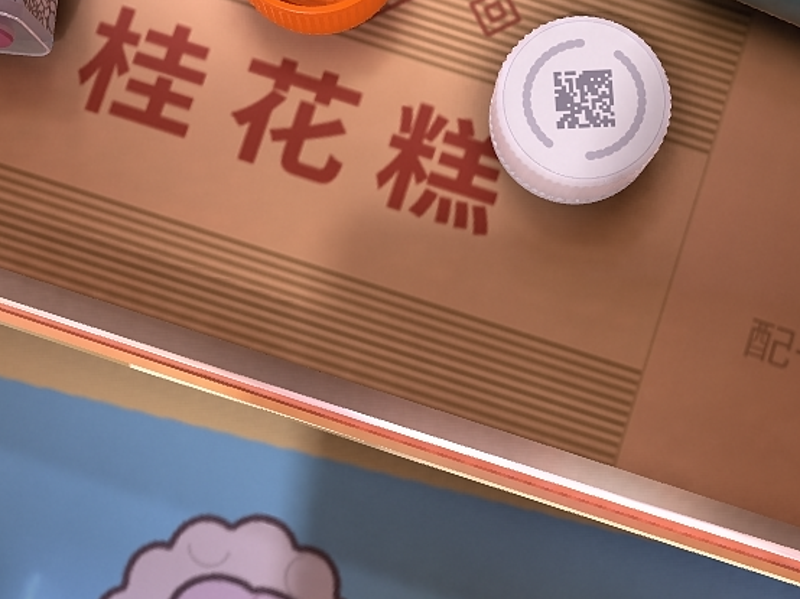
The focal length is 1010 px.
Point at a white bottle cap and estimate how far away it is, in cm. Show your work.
Position in the image: (562, 133)
Endpoints: (557, 201), (603, 18)
Size in pixels = sqrt((603 - 557)^2 + (201 - 18)^2) = 189 px
Real size: about 3.1 cm
Distance from the camera = focal length * real size / size in pixels = 1010 * 3.1 / 189 = 16.6 cm
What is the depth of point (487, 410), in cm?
17.5
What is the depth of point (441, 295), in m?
0.177
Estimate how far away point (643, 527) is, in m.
0.143
